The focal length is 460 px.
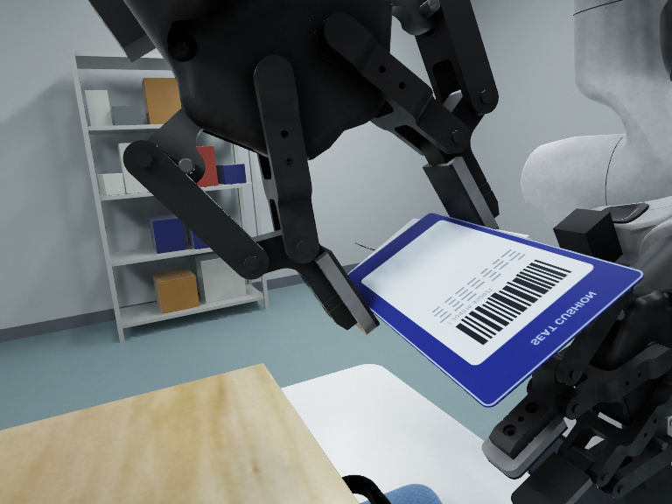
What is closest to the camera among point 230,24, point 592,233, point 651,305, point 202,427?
point 230,24

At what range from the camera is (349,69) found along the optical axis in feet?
0.510

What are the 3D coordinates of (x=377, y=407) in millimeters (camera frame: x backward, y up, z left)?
(-725, -247, -66)

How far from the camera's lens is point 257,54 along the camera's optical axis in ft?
0.490

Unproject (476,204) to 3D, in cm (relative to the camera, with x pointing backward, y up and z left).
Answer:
(-18.1, 1.9, -5.6)

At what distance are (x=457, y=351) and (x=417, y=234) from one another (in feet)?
0.265

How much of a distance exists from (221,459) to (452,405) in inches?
77.28

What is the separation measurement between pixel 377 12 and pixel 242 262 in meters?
0.099

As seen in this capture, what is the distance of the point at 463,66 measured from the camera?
0.169 meters

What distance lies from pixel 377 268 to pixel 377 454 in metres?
0.493

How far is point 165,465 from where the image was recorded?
0.767 ft

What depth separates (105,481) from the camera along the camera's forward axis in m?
0.225

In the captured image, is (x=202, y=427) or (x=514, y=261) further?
(x=202, y=427)

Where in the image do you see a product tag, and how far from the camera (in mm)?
(538, 296), 133 mm

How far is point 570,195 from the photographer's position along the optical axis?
0.556 metres

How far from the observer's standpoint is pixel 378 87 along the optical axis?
15.6 centimetres

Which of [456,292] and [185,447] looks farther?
[185,447]

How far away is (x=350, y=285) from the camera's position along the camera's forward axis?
0.170 metres
